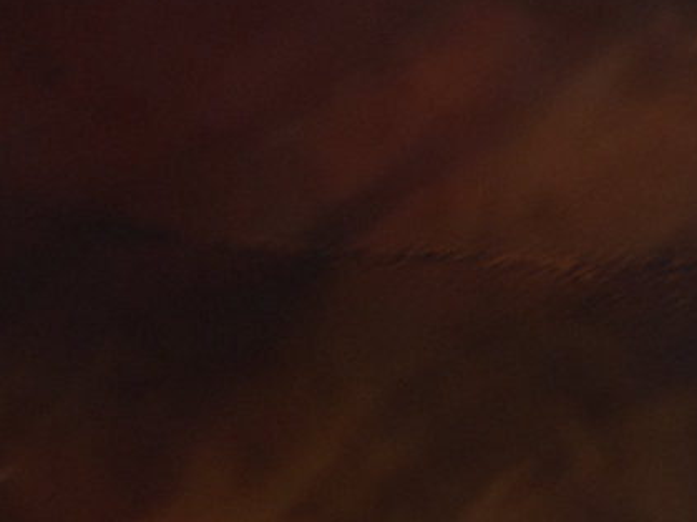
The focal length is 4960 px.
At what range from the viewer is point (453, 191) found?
655 mm

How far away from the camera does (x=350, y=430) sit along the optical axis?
24.92 inches

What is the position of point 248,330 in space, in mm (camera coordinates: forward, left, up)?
(644, 13, -9)

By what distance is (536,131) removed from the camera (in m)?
0.660

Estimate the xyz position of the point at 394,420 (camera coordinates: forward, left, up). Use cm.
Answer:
(63.3, -0.6, -2.0)

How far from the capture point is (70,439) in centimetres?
63.6

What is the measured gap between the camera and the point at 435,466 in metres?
0.628

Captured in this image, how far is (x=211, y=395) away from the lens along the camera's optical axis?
63.8 cm

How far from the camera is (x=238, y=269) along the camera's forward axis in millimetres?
651

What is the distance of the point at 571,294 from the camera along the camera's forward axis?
25.31 inches

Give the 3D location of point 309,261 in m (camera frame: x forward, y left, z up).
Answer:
(0.650, 0.005, 0.000)

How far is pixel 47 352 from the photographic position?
0.645 metres
